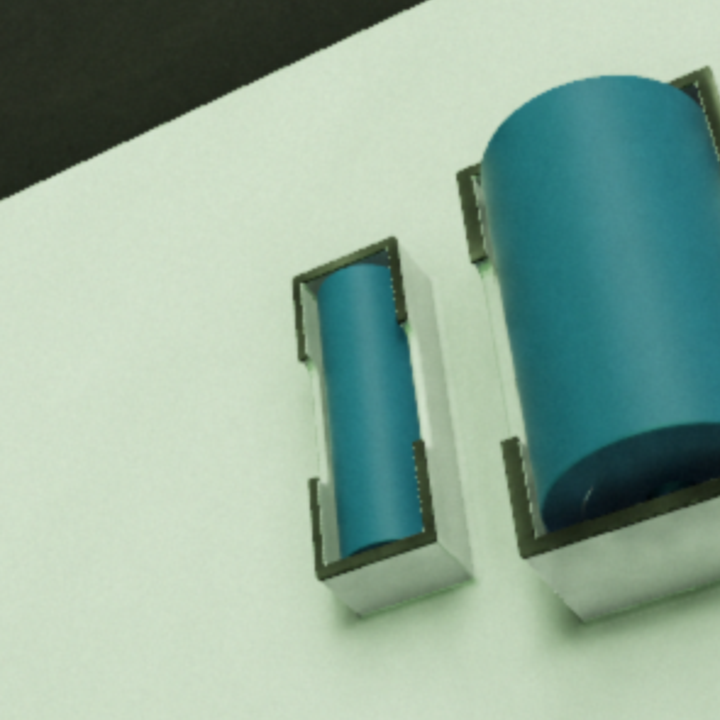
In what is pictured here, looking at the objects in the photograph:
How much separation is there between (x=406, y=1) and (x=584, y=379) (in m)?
0.13

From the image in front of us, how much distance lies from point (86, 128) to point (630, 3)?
4.73 inches

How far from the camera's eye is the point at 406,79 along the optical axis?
0.992ft

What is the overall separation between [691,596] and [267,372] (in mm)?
85

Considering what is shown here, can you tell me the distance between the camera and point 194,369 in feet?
0.95

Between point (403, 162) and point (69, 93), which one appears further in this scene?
point (69, 93)

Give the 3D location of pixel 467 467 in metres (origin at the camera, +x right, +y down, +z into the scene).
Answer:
(0.015, 0.016, 0.253)

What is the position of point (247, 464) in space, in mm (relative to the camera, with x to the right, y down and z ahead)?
(-18, 17, 274)

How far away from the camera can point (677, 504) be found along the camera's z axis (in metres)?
0.21

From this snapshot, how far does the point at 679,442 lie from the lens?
205mm

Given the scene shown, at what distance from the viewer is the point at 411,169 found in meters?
0.29

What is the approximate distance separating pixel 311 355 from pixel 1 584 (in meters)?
0.07

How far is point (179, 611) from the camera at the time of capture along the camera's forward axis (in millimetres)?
265

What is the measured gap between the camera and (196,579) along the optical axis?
267mm

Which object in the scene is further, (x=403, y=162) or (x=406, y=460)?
(x=403, y=162)

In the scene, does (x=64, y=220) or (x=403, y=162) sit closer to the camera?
(x=403, y=162)

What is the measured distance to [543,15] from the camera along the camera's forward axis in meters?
0.29
